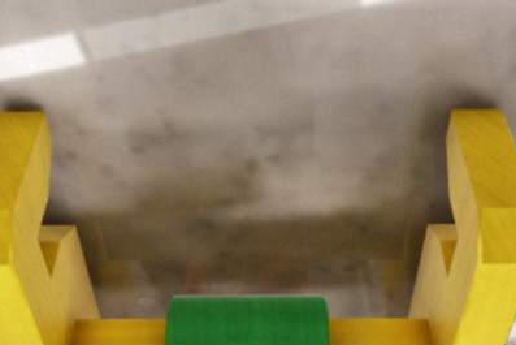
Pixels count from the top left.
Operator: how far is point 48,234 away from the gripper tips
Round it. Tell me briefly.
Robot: 3cm from the fingertips.
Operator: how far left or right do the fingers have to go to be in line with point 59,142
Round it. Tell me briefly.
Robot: Roughly 2cm to the left.
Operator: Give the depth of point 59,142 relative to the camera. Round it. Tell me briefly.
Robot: Its depth is about 9cm.
